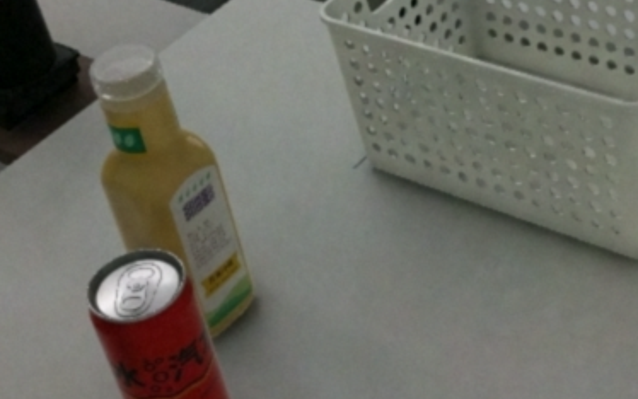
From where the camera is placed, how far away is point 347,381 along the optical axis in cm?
86.7

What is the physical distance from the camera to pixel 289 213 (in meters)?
1.00

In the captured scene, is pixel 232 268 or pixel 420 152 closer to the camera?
pixel 232 268

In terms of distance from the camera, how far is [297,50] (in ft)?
3.80

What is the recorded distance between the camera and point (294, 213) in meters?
1.00

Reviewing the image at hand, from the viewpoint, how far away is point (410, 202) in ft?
3.23

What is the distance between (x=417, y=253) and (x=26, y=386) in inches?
10.65

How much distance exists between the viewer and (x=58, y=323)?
0.96 metres

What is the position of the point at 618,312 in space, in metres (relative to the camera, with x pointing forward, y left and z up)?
(0.866, -0.190, -0.072)

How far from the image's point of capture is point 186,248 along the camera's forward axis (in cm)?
86.4

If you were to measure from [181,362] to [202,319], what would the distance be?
0.03 meters

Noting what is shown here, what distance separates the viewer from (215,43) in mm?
1188

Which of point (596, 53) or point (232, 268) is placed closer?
point (232, 268)

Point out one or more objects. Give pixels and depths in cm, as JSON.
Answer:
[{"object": "white basket", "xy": [635, 162], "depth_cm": 83.2}, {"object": "red soda can", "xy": [161, 386], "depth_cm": 76.0}, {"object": "yellow drink bottle", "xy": [190, 203], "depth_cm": 85.1}]

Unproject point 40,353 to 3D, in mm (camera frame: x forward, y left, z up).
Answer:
(938, 184, -102)

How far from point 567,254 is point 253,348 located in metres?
0.22

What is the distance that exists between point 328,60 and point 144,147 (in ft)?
1.11

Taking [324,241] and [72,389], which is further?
[324,241]
